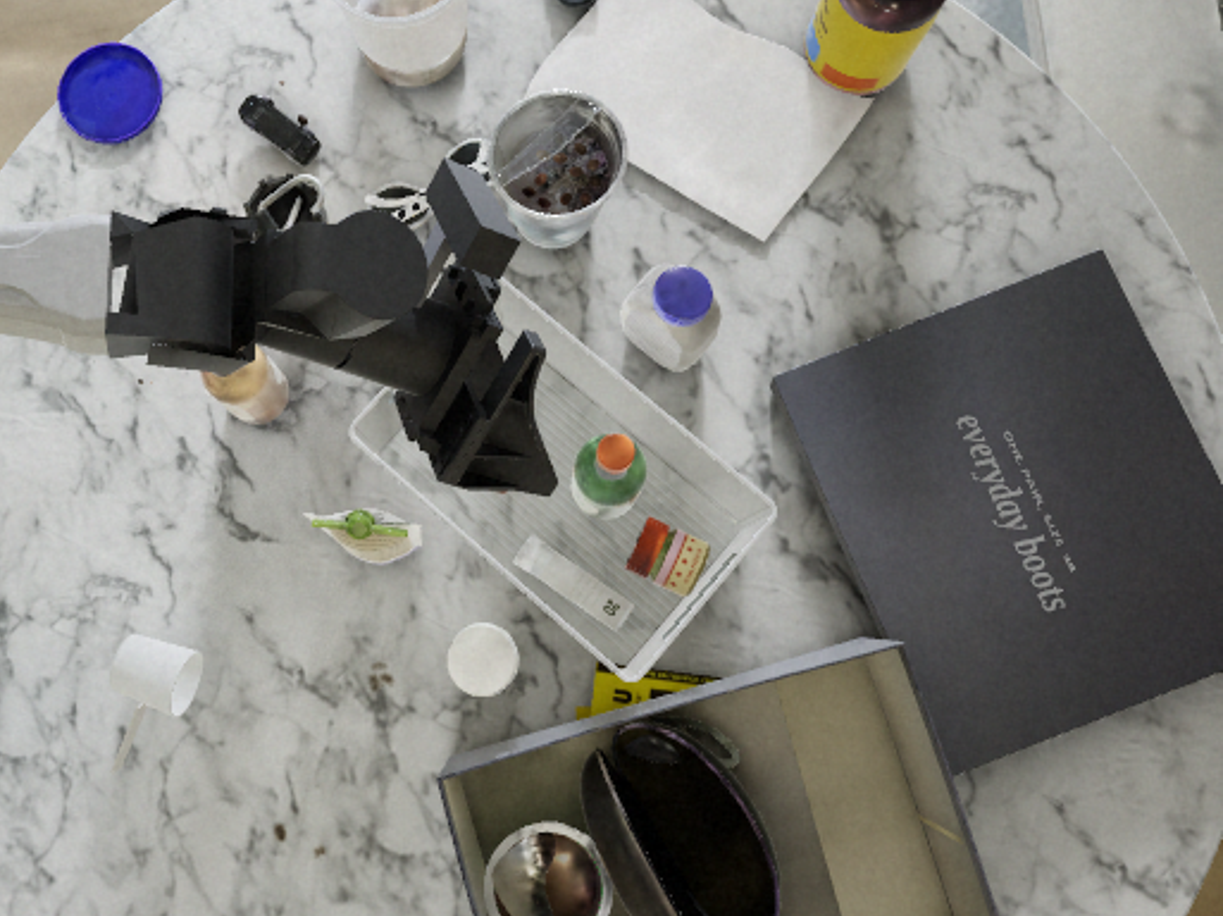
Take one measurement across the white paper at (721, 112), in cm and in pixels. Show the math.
True span ≈ 22.8 cm
Edge pixels: (577, 25), (819, 171)
Apparent span = √((819 - 577)² + (171 - 25)²) = 283 px
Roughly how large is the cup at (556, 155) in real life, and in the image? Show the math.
True span ≈ 10.6 cm
Edge pixels: (512, 218), (596, 100)
Apparent span = √((596 - 512)² + (218 - 100)²) = 145 px
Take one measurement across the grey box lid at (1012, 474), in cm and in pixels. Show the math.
True span ≈ 30.3 cm
Edge pixels: (940, 312), (1118, 710)
Apparent span = √((1118 - 940)² + (710 - 312)²) = 436 px
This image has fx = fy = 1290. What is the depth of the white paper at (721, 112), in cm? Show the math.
Depth = focal length × true span / apparent span = 1290 × 22.8 / 283 = 103.9 cm
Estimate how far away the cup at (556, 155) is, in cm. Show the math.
Depth = focal length × true span / apparent span = 1290 × 10.6 / 145 = 94.3 cm
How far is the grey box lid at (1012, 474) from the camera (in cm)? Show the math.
Depth = focal length × true span / apparent span = 1290 × 30.3 / 436 = 89.6 cm
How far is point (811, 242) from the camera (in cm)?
100.9
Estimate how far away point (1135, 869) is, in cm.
90.6
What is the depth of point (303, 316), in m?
0.67
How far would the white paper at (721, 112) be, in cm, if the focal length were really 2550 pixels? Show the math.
Depth = focal length × true span / apparent span = 2550 × 22.8 / 283 = 205.4 cm
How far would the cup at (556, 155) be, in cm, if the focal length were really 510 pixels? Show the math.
Depth = focal length × true span / apparent span = 510 × 10.6 / 145 = 37.3 cm
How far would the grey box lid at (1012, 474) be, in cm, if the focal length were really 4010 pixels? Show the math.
Depth = focal length × true span / apparent span = 4010 × 30.3 / 436 = 278.7 cm
